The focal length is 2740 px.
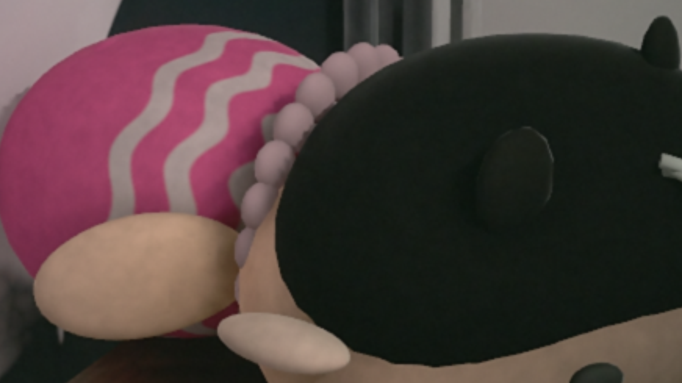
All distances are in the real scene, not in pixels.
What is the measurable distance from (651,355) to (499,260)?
40 millimetres

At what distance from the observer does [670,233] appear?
0.545 m

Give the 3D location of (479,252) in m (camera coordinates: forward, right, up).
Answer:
(0.529, 0.027, -0.012)

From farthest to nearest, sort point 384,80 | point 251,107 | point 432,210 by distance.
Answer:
point 251,107, point 384,80, point 432,210

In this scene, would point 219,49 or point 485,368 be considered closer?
point 485,368

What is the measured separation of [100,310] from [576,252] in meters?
0.114

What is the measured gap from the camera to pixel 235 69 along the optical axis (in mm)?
614

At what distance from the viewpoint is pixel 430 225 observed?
0.531 metres

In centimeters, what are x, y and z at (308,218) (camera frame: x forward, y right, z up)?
(54.8, -0.6, -0.5)

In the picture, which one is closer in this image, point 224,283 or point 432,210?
point 432,210

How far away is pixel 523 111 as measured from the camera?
54.9cm

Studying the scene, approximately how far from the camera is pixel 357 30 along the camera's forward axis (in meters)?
0.777

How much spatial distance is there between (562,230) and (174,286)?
0.098 m

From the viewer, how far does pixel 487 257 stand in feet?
1.736

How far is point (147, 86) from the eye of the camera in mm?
609

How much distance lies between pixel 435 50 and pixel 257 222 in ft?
0.172

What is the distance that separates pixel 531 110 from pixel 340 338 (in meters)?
0.060

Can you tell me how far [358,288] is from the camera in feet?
1.751

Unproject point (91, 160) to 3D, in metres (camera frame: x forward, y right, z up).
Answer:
(0.604, -0.055, 0.007)

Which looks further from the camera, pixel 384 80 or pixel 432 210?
pixel 384 80

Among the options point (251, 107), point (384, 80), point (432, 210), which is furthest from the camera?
point (251, 107)

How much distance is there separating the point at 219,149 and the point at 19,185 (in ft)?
0.165

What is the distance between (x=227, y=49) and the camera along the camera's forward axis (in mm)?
621
